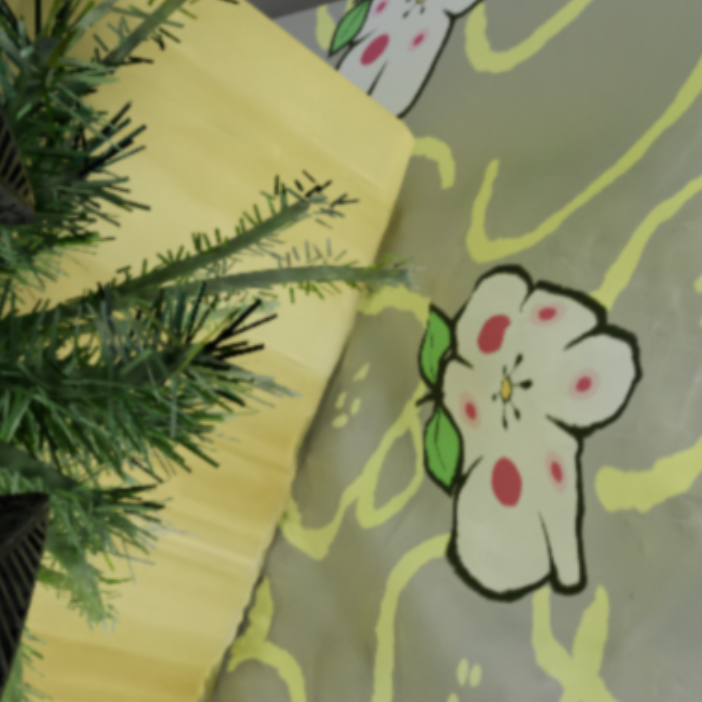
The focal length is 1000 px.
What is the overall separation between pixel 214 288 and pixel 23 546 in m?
0.125

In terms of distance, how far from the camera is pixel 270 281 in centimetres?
29.1

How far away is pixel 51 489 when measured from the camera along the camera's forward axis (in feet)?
0.920

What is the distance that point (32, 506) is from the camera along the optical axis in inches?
7.33

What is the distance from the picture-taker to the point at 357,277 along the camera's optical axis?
0.289 m

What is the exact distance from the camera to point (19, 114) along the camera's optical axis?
0.226 metres

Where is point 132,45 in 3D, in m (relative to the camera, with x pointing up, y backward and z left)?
(0.073, -0.249, 0.052)

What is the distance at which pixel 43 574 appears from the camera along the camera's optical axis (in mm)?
384

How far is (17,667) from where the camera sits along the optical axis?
28.5 centimetres

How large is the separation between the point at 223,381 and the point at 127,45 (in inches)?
3.72

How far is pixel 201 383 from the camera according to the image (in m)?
0.202

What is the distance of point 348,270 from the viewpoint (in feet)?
0.951

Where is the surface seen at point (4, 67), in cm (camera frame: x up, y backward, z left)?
(6.1, -22.5, 7.5)

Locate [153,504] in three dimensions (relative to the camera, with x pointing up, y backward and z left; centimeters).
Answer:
(-4.5, -29.2, 5.7)

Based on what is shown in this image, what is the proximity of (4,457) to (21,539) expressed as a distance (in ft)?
0.362
